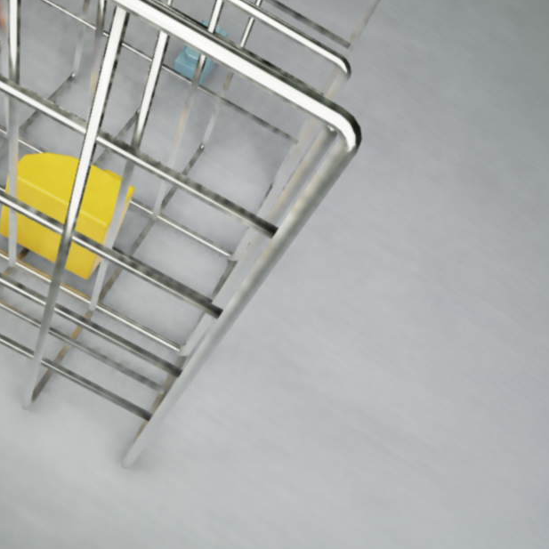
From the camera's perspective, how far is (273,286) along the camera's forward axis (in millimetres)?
258

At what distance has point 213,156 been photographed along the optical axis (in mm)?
277

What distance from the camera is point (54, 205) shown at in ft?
0.669

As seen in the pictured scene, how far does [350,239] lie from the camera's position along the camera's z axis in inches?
11.07

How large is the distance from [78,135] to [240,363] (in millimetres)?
104

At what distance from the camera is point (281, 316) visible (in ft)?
0.830

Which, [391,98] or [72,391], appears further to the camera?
[391,98]

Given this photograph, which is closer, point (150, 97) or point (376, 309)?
point (150, 97)

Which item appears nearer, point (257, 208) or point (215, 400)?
point (215, 400)

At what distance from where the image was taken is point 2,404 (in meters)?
0.207

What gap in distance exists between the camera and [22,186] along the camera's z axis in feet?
0.664

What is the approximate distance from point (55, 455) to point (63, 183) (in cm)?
7.7

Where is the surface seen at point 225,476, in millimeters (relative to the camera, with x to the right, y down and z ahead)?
(-15, 61, 220)

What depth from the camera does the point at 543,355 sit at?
288 millimetres

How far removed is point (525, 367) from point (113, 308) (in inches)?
6.41

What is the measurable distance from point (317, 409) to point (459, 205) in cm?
12.6

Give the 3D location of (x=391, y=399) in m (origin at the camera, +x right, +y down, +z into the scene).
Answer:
(0.042, 0.044, 0.253)
